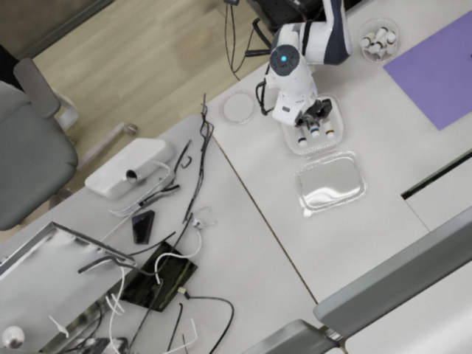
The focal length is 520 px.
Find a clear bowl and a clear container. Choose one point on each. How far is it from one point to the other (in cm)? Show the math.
Clear bowl: pixel (375, 23), depth ≈ 149.9 cm
Clear container: pixel (314, 191), depth ≈ 140.8 cm
Gap across the image ≈ 52.1 cm
Depth gap = 149.9 - 140.8 = 9.1 cm
Straight-line distance = √(gap across the image² + depth gap²) = √(52.1² + 9.1²) = 52.9 cm
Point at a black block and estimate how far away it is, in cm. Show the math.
Position in the image: (141, 220)
Edge pixels: (143, 213), (143, 244)
Size in the image = 244 - 213 = 31 px
Actual size ≈ 9.5 cm
Depth = focal length · actual size / size in the image = 520 · 9.5 / 31 = 159.4 cm
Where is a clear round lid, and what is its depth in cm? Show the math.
Position in the image: (243, 100)
Edge pixels: (224, 120), (252, 93)
Size in the image = √((252 - 224)² + (120 - 93)²) = 39 px
Actual size ≈ 12.3 cm
Depth = focal length · actual size / size in the image = 520 · 12.3 / 39 = 164.0 cm
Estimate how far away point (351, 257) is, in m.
1.336
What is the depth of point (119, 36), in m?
2.879
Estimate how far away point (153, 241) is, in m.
1.532
